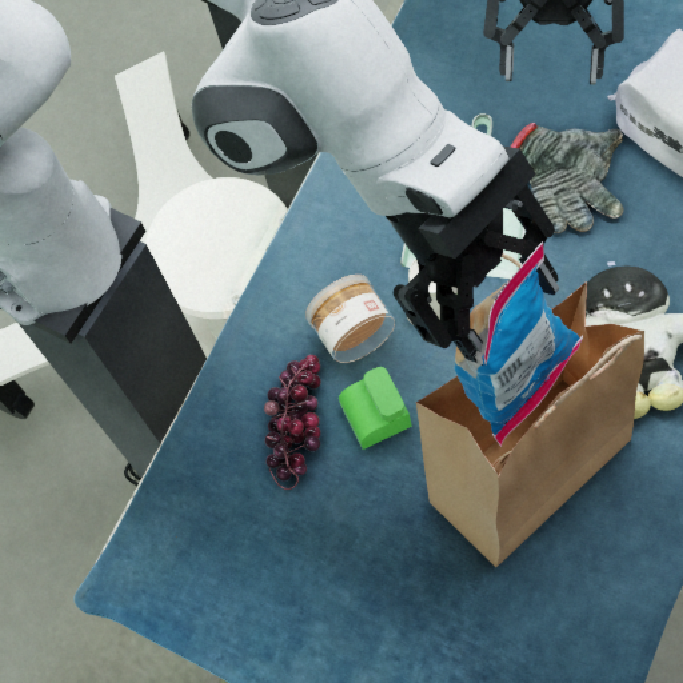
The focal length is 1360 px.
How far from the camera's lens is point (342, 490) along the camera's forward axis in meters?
1.502

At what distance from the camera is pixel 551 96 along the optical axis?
66.14 inches

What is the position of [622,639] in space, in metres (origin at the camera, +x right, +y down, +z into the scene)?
(0.289, 0.307, 1.398)

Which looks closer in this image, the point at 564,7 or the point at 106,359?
the point at 564,7

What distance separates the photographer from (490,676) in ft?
4.588

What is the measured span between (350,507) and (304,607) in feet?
0.394

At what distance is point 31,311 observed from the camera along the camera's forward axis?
161.4cm

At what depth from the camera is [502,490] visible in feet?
4.115

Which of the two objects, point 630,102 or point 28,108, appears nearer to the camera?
point 28,108

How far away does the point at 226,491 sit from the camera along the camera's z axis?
151.8 cm

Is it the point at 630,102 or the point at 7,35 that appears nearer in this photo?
the point at 7,35

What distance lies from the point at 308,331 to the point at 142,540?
1.009 feet

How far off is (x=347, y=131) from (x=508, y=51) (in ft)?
1.677

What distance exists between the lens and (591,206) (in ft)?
5.242

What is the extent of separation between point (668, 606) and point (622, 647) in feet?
0.216

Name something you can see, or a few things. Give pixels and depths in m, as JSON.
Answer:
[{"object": "green block", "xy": [374, 412], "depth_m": 1.493}, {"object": "dark red grapes", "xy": [296, 416], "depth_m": 1.521}, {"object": "blue snack bag", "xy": [512, 350], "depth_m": 1.091}]

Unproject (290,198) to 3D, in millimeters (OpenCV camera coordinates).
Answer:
(-86, -240, 2274)

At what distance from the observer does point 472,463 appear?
50.56 inches
